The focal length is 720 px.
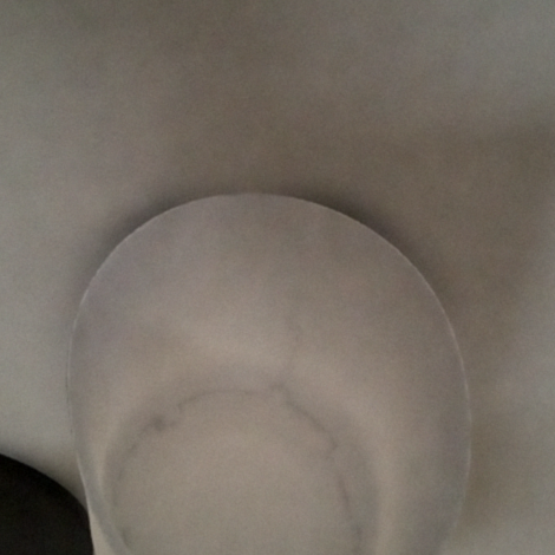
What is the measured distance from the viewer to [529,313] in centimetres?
15.5

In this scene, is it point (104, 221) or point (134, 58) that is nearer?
point (134, 58)

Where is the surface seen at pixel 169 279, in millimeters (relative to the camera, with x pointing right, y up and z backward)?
(-18, 0, -123)

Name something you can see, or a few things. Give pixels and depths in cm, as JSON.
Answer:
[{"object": "white cup", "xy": [246, 370], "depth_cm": 15.3}]

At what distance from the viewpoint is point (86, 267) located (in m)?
0.128

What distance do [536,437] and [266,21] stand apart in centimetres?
14.3

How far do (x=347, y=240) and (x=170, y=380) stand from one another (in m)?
0.050

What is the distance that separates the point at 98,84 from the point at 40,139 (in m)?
0.013

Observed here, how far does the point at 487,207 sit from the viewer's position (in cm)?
13.0

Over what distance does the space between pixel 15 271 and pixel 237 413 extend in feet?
0.185

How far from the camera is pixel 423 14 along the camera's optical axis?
0.101 m

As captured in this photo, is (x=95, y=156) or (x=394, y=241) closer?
(x=95, y=156)

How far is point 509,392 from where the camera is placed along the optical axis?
0.178 meters

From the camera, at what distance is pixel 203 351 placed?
0.145 meters

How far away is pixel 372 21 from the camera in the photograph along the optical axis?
10.0 cm

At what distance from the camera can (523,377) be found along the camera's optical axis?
17.4 centimetres

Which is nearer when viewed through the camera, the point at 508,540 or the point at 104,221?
the point at 104,221

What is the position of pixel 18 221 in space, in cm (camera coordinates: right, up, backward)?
(-4.3, 0.9, -11.8)
